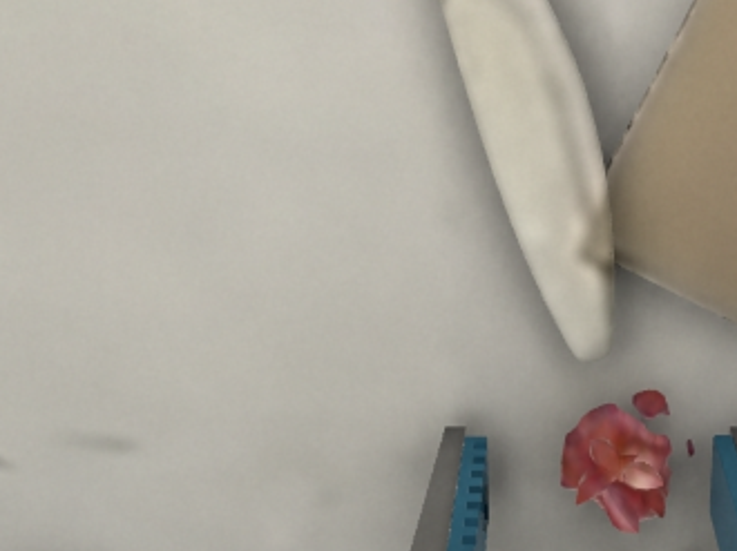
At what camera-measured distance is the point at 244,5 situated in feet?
0.49

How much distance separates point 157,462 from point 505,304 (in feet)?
0.22

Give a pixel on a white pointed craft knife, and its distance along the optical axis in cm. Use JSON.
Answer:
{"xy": [577, 271], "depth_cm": 14.5}

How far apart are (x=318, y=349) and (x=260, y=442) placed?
0.070 ft

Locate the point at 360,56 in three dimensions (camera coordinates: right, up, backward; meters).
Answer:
(-0.001, 0.034, -0.150)

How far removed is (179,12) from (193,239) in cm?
3.7

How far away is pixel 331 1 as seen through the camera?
0.15 m

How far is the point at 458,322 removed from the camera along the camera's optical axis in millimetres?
165

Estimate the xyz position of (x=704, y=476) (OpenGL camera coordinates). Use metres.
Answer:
(0.059, -0.036, -0.168)

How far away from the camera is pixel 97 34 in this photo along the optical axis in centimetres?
15.6

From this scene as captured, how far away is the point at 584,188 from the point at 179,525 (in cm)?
9.8

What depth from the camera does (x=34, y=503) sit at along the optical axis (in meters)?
0.19

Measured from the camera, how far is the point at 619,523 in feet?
0.53

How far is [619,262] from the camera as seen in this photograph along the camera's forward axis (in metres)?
0.15

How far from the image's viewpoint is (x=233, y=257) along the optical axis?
0.17 m
